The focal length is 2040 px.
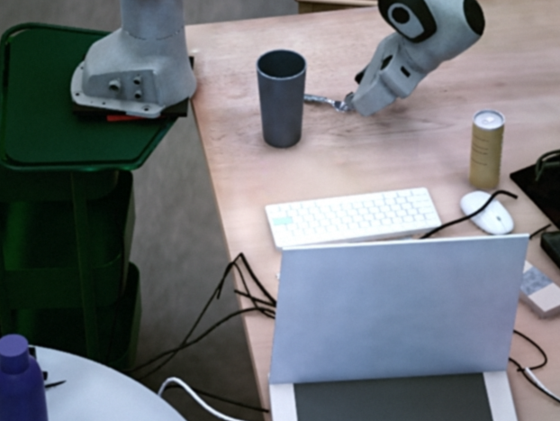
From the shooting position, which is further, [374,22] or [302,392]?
[374,22]

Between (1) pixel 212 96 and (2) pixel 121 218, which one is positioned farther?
(2) pixel 121 218

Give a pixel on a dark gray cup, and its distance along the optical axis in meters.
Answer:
(275, 79), 3.426 meters

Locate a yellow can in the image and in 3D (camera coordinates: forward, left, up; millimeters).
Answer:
[481,173], at (3424, -338, 62)

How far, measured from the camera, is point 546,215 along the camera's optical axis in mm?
3391

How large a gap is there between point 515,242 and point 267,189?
1.982ft

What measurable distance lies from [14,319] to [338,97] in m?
0.92

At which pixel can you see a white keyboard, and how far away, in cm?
(289, 222), 337.3 cm

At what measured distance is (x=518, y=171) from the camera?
3.47m

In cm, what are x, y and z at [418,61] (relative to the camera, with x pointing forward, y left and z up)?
(345.4, -23.4, 25.2)

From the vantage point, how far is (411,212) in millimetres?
3389

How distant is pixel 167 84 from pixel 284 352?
2.368 feet

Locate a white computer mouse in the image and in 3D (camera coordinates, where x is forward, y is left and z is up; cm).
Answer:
(492,215), at (336.6, -35.0, -0.9)

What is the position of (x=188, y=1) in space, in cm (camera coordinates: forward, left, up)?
(519.4, 23.3, 53.2)

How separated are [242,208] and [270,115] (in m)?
0.18

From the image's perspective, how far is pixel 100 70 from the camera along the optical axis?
3.58 metres

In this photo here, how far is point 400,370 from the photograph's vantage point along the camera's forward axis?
3.08m

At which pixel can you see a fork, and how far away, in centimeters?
(341, 107), 362.2 centimeters

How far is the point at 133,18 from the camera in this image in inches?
138.22

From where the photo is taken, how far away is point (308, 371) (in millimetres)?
3064

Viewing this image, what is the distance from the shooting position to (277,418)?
3017mm

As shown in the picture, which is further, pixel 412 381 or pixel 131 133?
pixel 131 133
